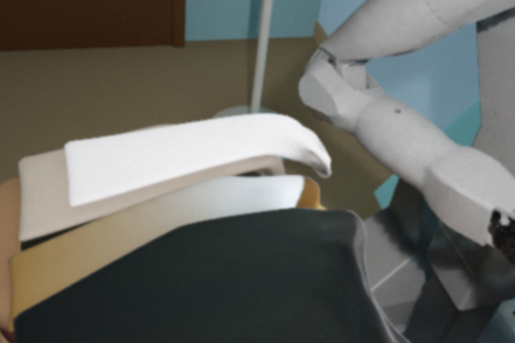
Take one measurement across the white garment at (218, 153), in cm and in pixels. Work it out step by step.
Physical span ≈ 30.7 cm
Endpoints: (67, 171), (321, 142)
Span in the image = √((321 - 67)² + (171 - 142)²) = 256 px
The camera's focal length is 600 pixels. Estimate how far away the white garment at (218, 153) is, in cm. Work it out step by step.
Depth = focal length × physical span / span in the image = 600 × 30.7 / 256 = 72.0 cm
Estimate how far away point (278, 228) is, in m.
0.596
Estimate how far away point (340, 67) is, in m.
1.032
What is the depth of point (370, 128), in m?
0.969
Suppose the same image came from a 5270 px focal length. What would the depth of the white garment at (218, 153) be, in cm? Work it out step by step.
Depth = focal length × physical span / span in the image = 5270 × 30.7 / 256 = 632.0 cm
